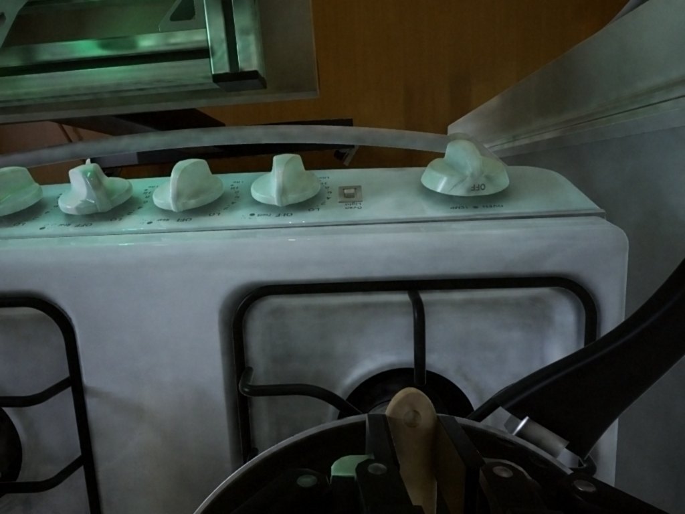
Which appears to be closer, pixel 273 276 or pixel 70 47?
pixel 273 276

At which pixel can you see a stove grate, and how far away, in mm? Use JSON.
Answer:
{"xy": [280, 289], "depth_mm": 274}

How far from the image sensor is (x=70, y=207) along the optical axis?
0.306 m

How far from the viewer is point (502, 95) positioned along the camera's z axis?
709 millimetres

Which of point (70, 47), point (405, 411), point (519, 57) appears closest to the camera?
point (405, 411)

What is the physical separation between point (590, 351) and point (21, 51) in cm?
45.5

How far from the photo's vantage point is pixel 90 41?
13.87 inches

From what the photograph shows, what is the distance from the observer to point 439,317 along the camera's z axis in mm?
301

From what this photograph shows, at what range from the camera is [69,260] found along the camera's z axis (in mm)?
277

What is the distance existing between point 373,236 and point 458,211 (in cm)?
6.6

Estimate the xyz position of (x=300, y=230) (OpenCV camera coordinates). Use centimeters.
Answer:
(-2.7, -1.7, 28.7)

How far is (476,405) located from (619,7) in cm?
123.3

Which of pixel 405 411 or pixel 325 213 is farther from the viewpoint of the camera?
pixel 325 213

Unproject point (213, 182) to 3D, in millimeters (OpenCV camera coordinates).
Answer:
(-96, -56, 327)

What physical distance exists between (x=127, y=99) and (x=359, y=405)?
0.341 meters

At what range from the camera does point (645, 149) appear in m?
0.375

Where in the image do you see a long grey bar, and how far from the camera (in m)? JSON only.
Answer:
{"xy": [172, 142], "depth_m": 0.421}

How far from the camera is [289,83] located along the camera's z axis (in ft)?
1.280

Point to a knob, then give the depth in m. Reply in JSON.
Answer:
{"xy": [186, 181], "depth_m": 0.308}

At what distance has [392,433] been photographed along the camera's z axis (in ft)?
0.506
